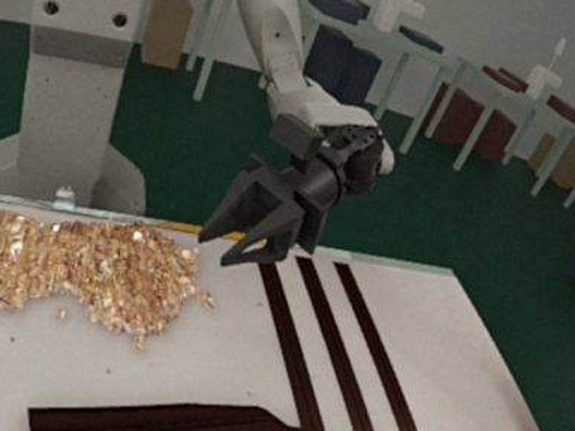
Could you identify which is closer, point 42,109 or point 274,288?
point 274,288

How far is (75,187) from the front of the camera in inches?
41.35

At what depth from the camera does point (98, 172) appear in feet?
3.425

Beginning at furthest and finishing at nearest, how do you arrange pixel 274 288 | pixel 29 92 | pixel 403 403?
pixel 29 92 → pixel 274 288 → pixel 403 403

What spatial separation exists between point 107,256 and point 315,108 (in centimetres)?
32.1

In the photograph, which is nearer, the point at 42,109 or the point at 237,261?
the point at 237,261

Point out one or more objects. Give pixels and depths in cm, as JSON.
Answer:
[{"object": "dark brown strip", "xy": [354, 298], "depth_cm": 73.4}]

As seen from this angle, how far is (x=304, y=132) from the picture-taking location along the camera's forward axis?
45.7 cm

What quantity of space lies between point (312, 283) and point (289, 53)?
0.480m

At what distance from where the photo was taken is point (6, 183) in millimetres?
1183

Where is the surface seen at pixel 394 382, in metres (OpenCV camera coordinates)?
(0.140, 0.205, 0.628)

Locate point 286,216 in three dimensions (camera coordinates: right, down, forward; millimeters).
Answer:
(-1, 1, 485)

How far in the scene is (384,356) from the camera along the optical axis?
0.659 m

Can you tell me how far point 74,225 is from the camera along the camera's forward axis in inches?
24.05

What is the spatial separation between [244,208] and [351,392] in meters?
0.251

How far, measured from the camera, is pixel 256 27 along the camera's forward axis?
36.69 inches

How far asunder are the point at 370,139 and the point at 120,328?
1.120 feet

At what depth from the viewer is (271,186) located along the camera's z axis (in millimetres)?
510
